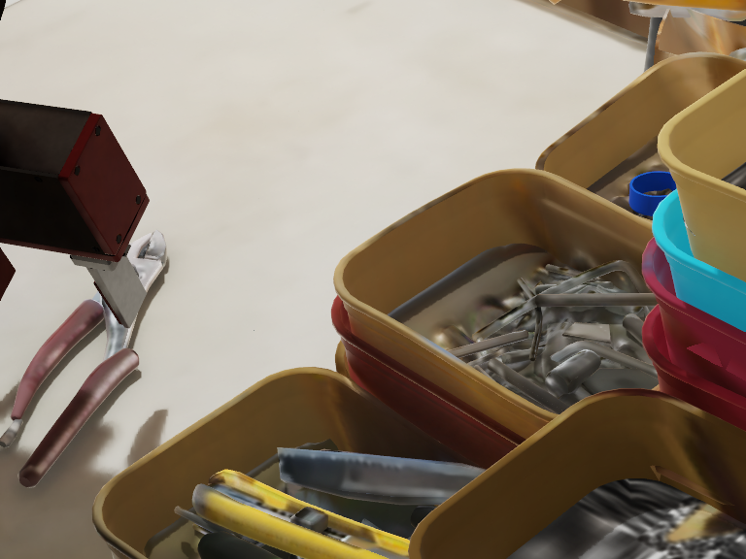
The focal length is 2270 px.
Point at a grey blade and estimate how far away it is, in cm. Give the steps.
Position in the image: (401, 481)
Endpoints: (377, 501), (381, 456)
Span in the image = √((381 − 377)² + (501 − 456)²) = 45 px
Physical span ≈ 2.3 cm
Distance from the camera = focal length × physical span / span in the image = 2270 × 2.3 / 45 = 116.0 cm
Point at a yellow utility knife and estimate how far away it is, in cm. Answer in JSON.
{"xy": [246, 511], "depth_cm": 113.1}
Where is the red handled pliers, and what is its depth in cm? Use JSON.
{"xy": [94, 394], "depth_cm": 129.6}
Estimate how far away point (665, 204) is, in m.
1.02
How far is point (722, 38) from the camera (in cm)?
142.0
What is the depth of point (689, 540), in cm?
101.7
